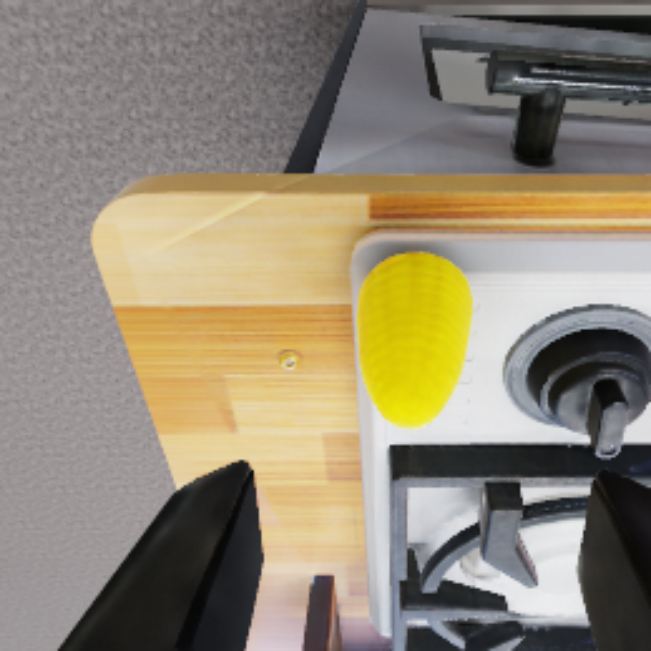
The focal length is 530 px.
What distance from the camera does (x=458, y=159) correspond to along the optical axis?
17.0 centimetres

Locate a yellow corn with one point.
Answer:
(405, 388)

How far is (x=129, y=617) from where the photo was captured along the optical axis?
0.075 metres

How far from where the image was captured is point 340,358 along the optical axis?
0.585ft

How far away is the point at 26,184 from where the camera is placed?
77.7 cm

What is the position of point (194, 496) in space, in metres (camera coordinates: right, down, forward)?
(-0.017, 0.022, 0.089)

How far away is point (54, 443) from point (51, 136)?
662mm

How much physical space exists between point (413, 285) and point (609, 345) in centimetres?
5.9

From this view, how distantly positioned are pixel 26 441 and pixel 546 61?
1.234 meters

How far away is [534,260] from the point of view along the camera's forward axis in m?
0.132

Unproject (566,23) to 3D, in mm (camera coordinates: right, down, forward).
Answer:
(207, -258, 373)

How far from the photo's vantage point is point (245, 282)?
6.36 inches

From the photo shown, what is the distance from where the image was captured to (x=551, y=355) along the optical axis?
5.62 inches

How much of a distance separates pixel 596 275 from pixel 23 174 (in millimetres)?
821

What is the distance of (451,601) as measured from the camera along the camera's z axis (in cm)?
21.2
